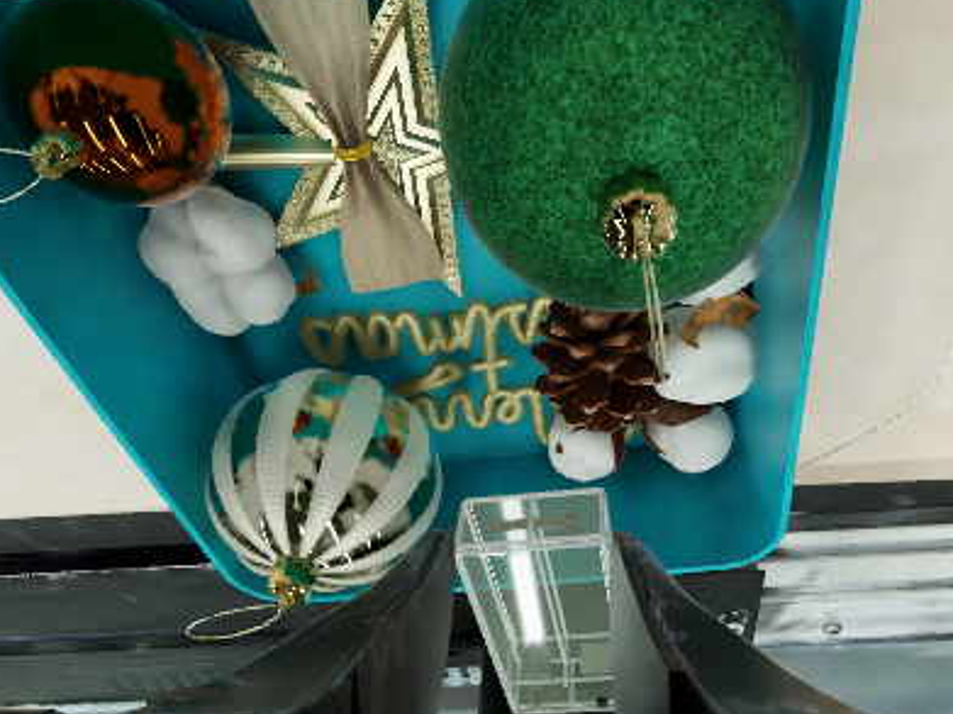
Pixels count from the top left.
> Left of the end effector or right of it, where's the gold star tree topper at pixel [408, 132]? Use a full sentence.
Horizontally, the gold star tree topper at pixel [408, 132] is offset from the gripper to the left.
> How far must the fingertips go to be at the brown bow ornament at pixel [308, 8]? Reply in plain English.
Straight-line range from the fingertips to the brown bow ornament at pixel [308, 8]: 12.6 centimetres.
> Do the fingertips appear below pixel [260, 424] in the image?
Yes.
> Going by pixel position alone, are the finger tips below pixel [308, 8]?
Yes.
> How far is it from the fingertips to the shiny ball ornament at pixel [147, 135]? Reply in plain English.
Straight-line range from the fingertips to the shiny ball ornament at pixel [147, 135]: 11.5 centimetres.
